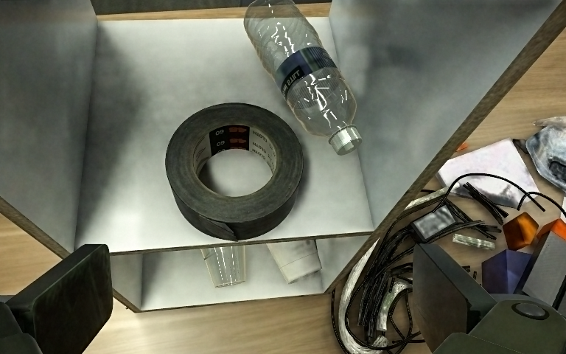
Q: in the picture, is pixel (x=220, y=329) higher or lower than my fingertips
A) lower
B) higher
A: A
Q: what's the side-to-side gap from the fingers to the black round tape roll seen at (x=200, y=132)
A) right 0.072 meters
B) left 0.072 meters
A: B
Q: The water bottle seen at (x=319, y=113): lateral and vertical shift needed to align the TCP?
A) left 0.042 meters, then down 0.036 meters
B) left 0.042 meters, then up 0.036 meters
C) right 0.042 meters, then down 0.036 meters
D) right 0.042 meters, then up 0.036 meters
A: D
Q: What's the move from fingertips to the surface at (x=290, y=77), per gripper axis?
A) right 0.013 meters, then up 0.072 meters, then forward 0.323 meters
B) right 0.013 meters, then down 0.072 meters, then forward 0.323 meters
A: A
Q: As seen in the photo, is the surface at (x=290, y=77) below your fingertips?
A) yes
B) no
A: B
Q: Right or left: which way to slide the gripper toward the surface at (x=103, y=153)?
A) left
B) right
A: A
